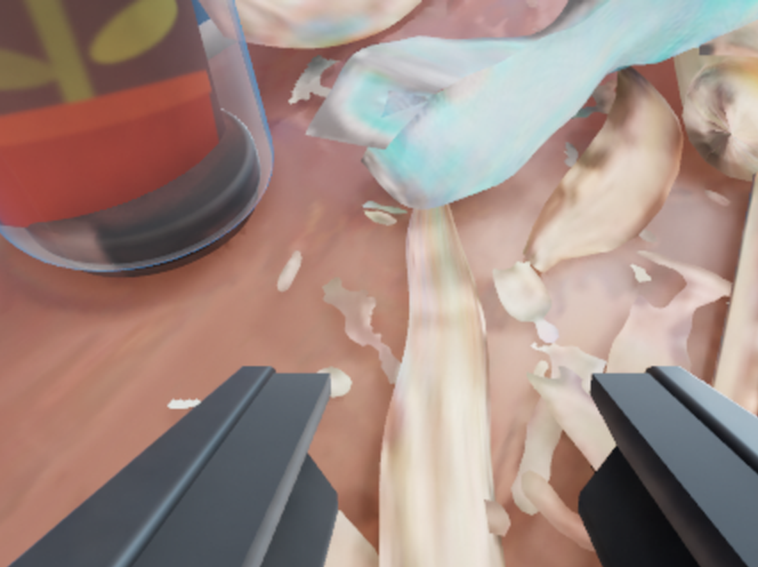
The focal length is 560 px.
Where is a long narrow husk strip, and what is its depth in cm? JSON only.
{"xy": [445, 484], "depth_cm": 8.8}
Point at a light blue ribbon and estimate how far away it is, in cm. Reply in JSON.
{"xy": [401, 114], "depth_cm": 10.4}
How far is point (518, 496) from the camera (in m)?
0.093
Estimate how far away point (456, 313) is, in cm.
11.0
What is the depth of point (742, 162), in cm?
12.4
